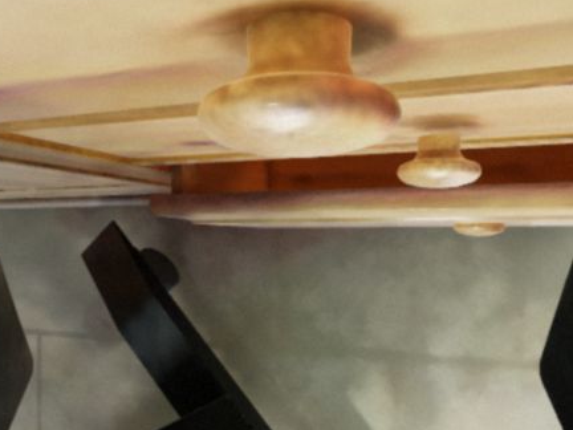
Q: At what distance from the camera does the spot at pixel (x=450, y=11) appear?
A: 125 mm
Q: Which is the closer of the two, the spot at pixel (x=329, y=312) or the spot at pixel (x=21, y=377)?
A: the spot at pixel (x=21, y=377)
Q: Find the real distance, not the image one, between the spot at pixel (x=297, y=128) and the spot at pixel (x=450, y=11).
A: 40 mm
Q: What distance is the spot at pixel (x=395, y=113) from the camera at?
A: 122 mm
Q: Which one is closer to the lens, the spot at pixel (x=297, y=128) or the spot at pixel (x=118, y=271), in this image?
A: the spot at pixel (x=297, y=128)
